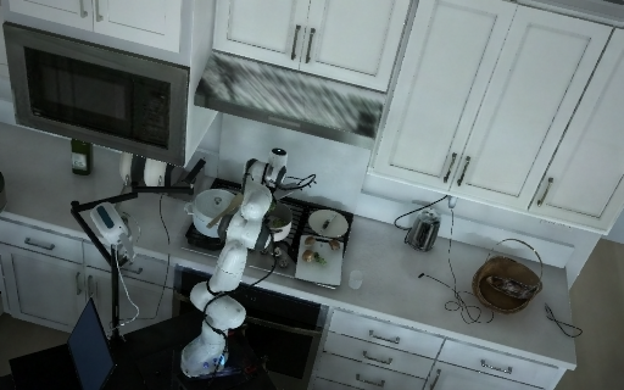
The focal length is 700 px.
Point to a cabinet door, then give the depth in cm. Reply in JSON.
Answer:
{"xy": [428, 141], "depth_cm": 301.1}

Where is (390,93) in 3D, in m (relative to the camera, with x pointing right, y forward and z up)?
(0.327, 2.920, 0.424)

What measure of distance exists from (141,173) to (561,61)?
213.3cm

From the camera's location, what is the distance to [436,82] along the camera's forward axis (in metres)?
2.830

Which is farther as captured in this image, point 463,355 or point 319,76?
point 463,355

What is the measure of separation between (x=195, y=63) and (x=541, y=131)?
1425 millimetres

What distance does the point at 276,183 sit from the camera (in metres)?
3.084

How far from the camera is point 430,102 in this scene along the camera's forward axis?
2893mm

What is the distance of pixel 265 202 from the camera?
2.834 meters

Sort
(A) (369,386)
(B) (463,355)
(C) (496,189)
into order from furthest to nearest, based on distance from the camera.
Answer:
1. (A) (369,386)
2. (B) (463,355)
3. (C) (496,189)

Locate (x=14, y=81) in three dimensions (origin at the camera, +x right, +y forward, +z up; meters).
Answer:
(-1.227, 2.888, 0.469)

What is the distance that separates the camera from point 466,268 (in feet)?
11.617

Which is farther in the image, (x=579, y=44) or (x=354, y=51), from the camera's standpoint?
(x=354, y=51)

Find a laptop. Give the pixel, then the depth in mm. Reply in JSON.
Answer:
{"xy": [89, 367], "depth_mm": 2807}

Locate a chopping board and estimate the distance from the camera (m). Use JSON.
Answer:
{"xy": [327, 278], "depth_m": 3.260}

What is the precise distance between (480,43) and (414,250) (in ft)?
4.097

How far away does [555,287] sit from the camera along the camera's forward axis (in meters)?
3.543

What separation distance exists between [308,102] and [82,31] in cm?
92.4

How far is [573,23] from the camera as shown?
2565 millimetres

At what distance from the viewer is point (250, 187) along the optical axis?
2912mm
